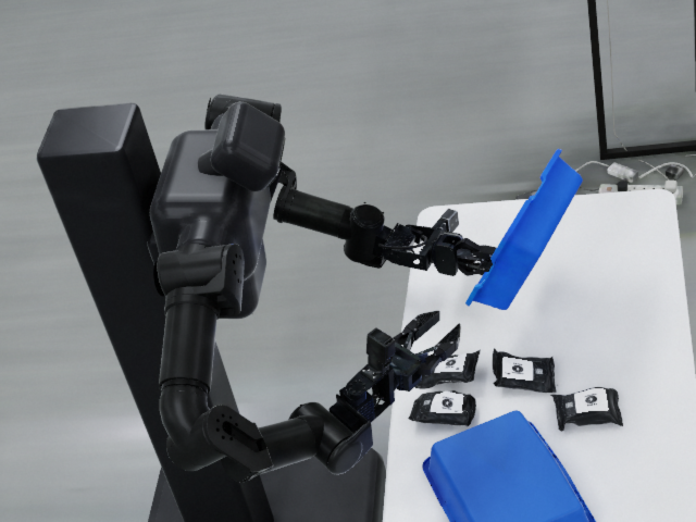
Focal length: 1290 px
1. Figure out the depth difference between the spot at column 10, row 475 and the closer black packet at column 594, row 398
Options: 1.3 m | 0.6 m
1.3 m
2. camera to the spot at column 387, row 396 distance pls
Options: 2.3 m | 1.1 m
2.3 m
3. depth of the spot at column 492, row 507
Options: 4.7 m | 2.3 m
2.3 m
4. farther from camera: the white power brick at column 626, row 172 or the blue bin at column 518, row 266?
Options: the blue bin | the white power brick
the white power brick
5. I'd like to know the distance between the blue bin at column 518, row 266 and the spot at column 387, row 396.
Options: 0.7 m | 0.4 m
0.4 m
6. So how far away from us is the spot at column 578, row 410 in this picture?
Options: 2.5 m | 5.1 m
2.5 m
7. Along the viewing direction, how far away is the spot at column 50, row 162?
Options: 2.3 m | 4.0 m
2.3 m
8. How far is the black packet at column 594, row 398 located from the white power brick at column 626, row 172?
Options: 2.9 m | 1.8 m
1.8 m
